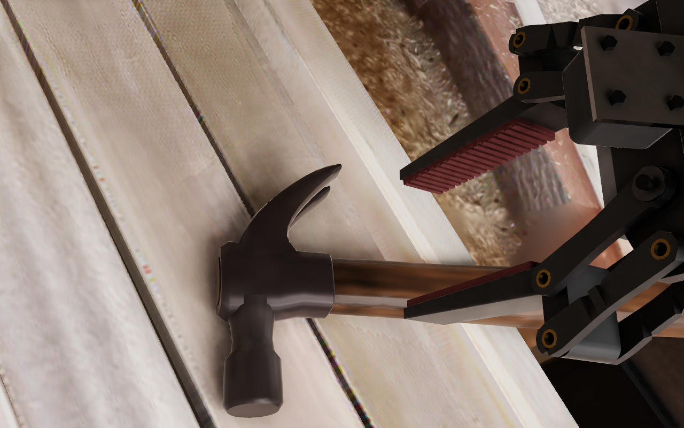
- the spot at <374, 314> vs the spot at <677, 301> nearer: The spot at <677, 301>
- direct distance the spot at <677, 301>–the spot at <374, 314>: 17 centimeters
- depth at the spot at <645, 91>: 18 centimeters
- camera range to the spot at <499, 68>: 167 centimeters
